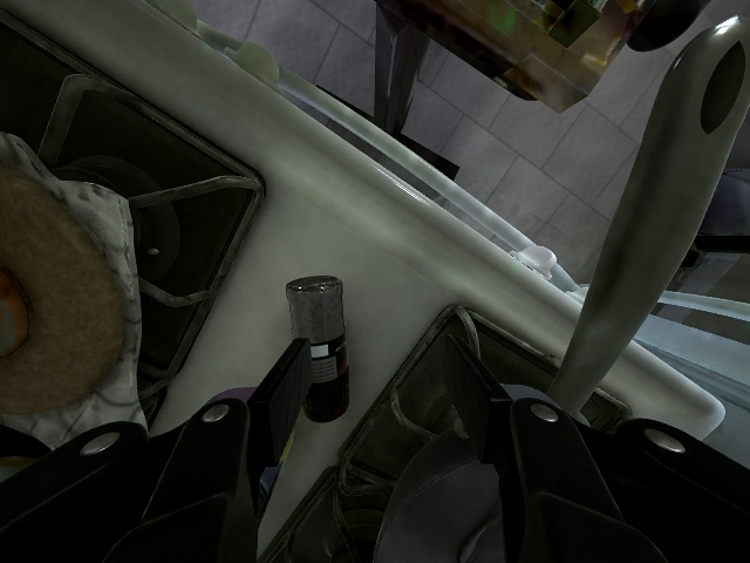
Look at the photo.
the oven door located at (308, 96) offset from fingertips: 86mm left; 220mm up; 235mm forward
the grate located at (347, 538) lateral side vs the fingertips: Left
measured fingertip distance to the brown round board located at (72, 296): 199mm
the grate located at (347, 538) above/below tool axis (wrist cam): 238mm down
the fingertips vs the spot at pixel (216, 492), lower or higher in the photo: Higher
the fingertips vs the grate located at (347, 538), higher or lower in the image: Higher
